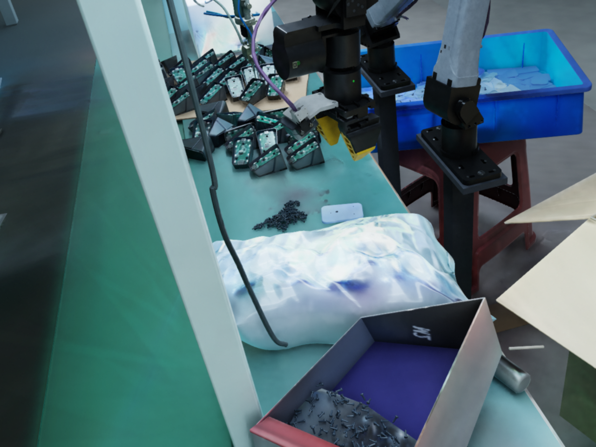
How far does the white plastic cover located at (340, 213) lie from the point of view of this shot? -> Around 1093 millimetres
Does the camera see pixel (225, 273) from a shorter distance than pixel (293, 409)? (Y/N) -> N
how far is pixel (228, 97) from the white plastic cover located at (340, 213) in real life -> Around 588 millimetres
Q: distance between pixel (435, 144) and pixel (220, 433)? -> Around 665 millimetres
Estimate the distance from the camera to pixel (220, 433). -> Around 783 millimetres
